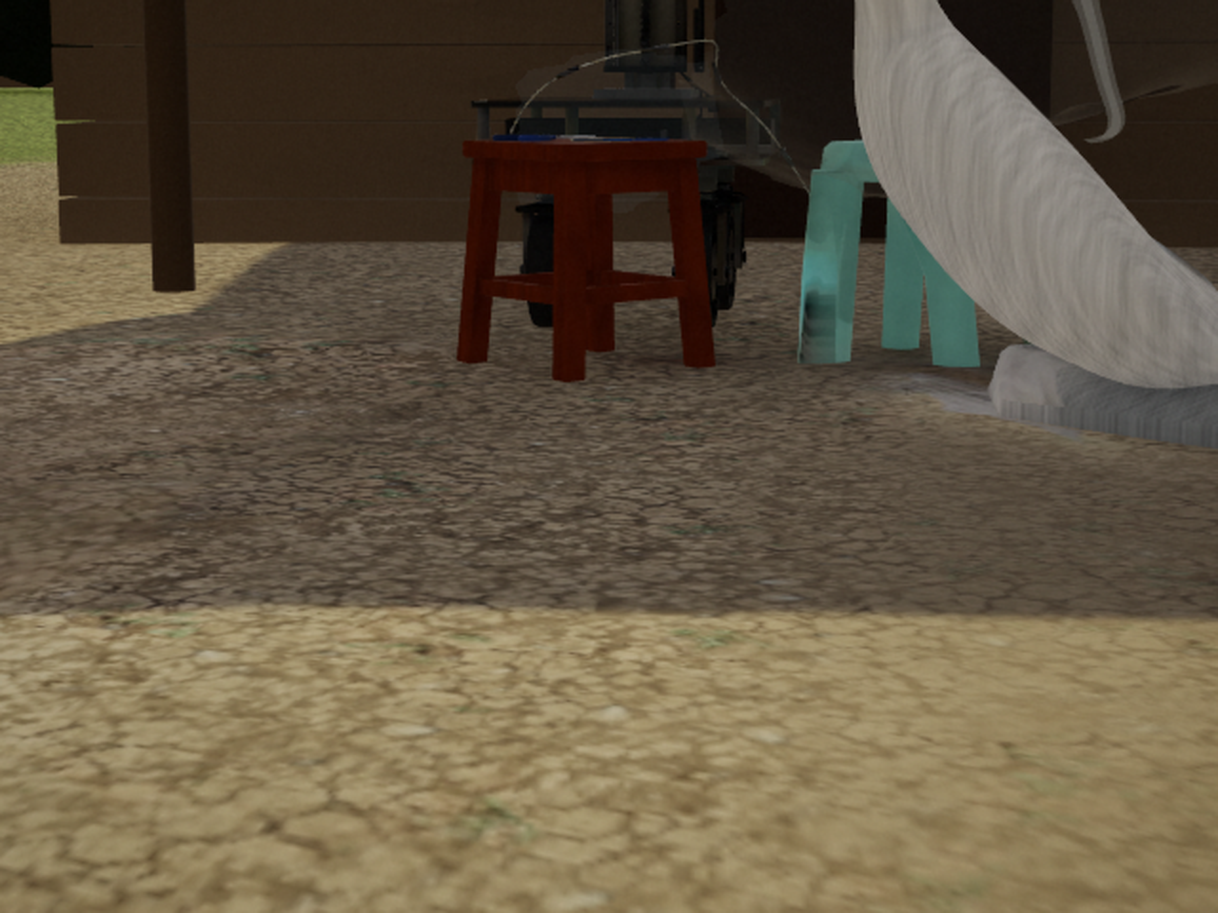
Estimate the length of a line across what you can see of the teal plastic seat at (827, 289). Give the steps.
True size ≈ 26.9 cm
Edge pixels: (822, 363), (836, 178)
Size in the image = √((836 - 822)² + (363 - 178)²) = 186 px
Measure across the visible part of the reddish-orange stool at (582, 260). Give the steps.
True size ≈ 35.7 cm
Edge pixels: (464, 260), (706, 260)
Size in the image = 706 - 464 = 242 px
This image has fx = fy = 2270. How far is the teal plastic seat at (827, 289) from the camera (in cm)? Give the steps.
Distance from the camera = focal length · true size / size in the image = 2270 · 26.9 / 186 = 328.3 cm
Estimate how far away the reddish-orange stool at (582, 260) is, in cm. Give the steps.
Distance from the camera = focal length · true size / size in the image = 2270 · 35.7 / 242 = 334.9 cm
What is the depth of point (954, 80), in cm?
269.7
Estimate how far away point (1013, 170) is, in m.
2.639
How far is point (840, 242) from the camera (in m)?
3.287
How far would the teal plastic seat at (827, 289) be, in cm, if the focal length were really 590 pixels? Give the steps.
Distance from the camera = focal length · true size / size in the image = 590 · 26.9 / 186 = 85.3 cm
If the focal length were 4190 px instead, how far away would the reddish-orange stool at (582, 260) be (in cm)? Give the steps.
Distance from the camera = focal length · true size / size in the image = 4190 · 35.7 / 242 = 618.1 cm
